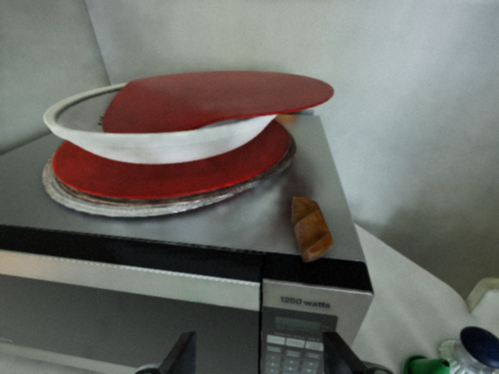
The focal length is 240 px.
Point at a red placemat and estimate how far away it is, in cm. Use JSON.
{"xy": [130, 110], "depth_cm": 35.8}
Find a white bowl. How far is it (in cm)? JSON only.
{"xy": [68, 117], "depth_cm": 34.9}
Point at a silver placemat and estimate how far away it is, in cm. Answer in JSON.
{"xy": [209, 195], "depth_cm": 28.0}
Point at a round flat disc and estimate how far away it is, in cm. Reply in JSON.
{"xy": [58, 197], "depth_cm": 28.7}
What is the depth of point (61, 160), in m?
0.35
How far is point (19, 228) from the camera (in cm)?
25.1
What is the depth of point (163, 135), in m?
0.24
